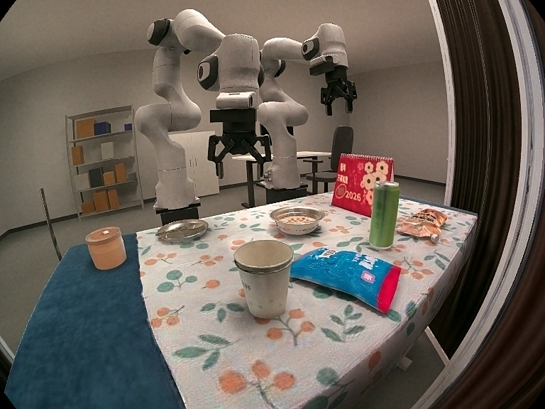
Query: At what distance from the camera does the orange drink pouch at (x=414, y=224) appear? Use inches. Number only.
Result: 18.6
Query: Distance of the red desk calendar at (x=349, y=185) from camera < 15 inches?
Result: No
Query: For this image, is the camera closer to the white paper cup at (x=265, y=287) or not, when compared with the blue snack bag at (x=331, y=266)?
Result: Yes
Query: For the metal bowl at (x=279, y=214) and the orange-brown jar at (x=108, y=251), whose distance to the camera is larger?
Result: metal bowl
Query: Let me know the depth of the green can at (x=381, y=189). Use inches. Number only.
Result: 15.6
